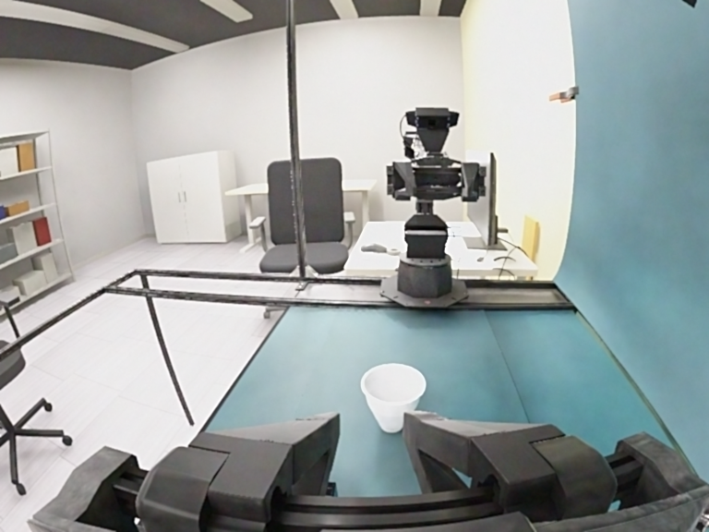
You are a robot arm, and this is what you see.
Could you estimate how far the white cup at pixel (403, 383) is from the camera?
0.442 metres
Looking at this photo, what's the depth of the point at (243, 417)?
0.446 metres
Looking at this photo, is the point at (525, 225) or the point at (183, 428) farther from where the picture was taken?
the point at (525, 225)
